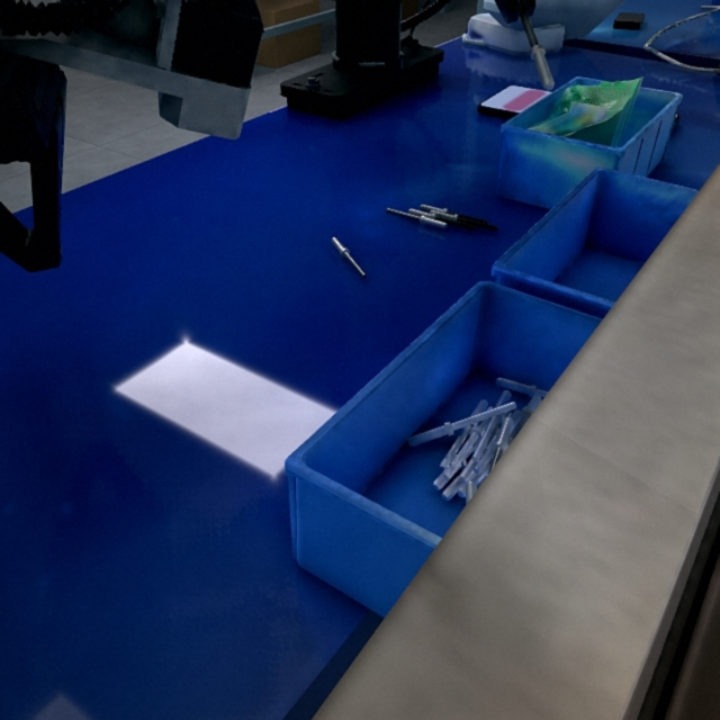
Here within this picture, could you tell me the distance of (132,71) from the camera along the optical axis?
25.1 centimetres

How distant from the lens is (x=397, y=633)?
0.326 ft

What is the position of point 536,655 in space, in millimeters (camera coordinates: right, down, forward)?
(24, 40, 98)

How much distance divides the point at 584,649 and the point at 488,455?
0.184m

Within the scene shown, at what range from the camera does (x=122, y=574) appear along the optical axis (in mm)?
255

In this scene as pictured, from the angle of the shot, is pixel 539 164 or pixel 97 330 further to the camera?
pixel 539 164

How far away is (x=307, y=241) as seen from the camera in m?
0.459

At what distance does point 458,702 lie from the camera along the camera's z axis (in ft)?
0.302

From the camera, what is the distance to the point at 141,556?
261 millimetres

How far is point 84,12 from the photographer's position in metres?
0.223

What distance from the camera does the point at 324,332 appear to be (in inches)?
14.83

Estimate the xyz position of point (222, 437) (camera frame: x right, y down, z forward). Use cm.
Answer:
(-6.0, 3.4, 31.2)

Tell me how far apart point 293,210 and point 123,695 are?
346mm

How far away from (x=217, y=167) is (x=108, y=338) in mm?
234

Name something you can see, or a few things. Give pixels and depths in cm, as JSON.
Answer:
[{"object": "green packet", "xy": [582, 111], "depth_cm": 46.2}, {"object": "collared pin", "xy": [431, 434], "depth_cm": 30.0}, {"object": "white cable", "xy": [699, 70], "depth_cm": 75.0}]

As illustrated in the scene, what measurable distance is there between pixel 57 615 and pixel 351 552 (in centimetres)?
10.3

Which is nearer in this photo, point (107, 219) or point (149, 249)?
point (149, 249)
